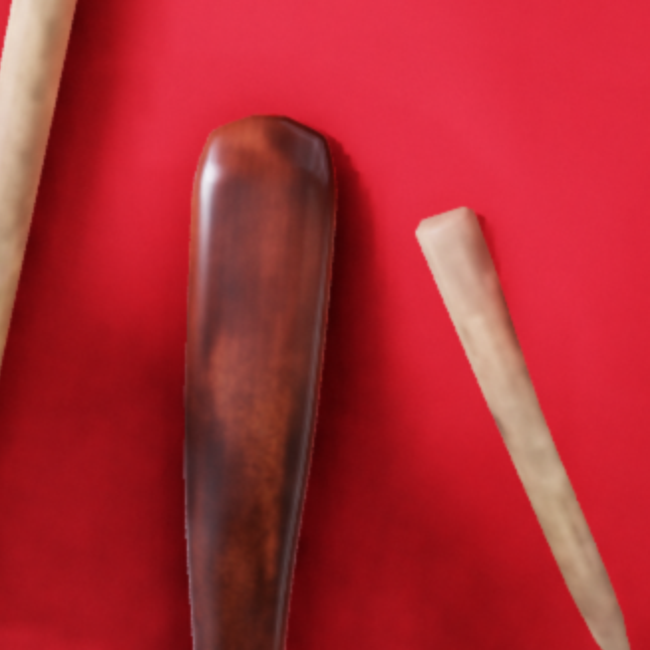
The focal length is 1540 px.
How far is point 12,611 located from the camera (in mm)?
196

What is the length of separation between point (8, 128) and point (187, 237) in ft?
0.08

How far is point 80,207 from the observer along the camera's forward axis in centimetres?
17.7

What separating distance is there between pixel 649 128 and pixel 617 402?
0.03m

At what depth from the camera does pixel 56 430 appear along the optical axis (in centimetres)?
18.8

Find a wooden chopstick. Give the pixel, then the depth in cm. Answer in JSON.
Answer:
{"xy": [511, 400], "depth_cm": 17.1}

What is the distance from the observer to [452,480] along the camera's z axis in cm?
18.0

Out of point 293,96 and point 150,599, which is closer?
point 293,96

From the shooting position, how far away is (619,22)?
159 mm

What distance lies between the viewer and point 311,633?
19.2cm

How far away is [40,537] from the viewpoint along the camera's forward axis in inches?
7.56

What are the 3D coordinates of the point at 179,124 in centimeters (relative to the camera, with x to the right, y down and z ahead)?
(-1.6, -2.2, 17.2)

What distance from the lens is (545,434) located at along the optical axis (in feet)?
0.57

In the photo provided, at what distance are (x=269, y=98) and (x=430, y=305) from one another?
0.03m

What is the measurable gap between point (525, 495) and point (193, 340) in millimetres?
42

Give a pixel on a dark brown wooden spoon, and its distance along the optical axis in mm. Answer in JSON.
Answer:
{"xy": [271, 352], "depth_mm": 169}

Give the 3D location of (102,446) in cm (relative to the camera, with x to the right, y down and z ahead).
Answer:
(-2.7, 1.5, 18.8)
